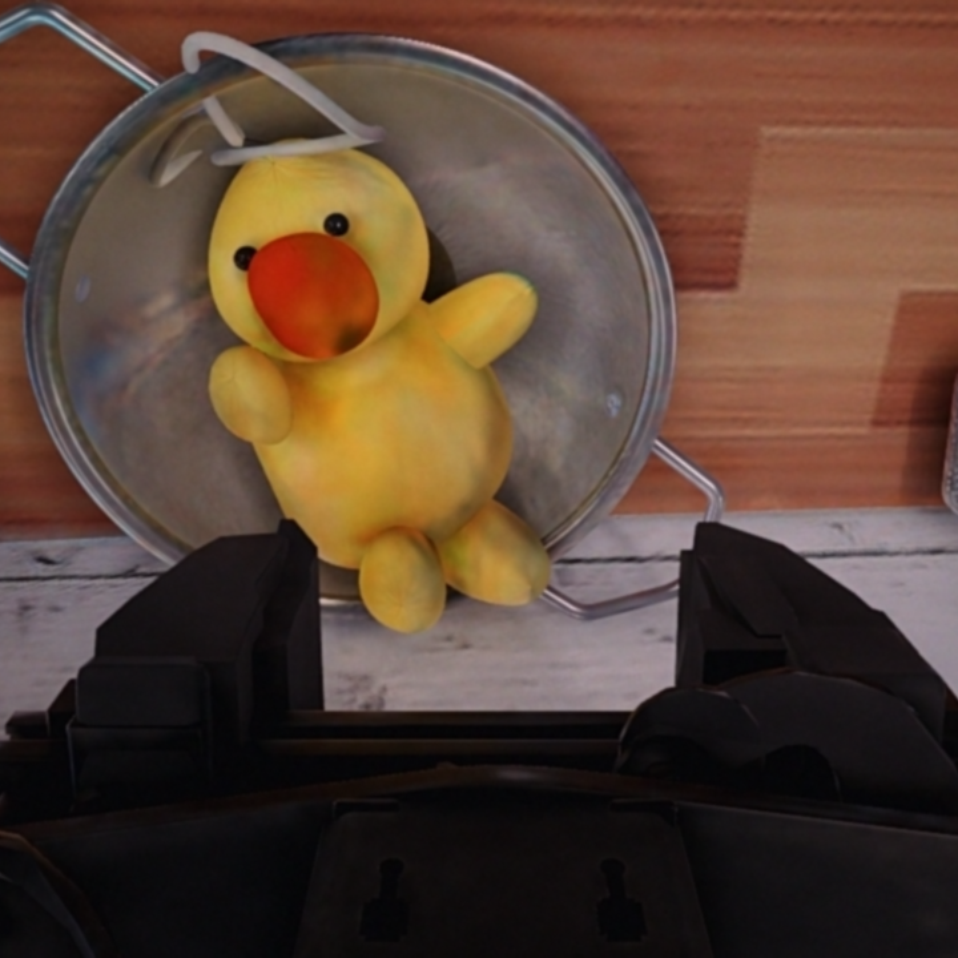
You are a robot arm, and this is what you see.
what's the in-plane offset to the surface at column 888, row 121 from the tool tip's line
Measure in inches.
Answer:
It needs 2.6in to the right and 2.4in up.
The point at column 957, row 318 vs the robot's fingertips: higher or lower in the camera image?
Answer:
The point at column 957, row 318 is higher in the camera image.
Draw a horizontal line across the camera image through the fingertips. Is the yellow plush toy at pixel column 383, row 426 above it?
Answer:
Yes.
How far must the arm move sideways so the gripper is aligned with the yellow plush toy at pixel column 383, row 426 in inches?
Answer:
About 0.7in to the left, I think.
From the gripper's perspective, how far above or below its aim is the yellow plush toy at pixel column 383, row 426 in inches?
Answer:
It's 0.6in up.
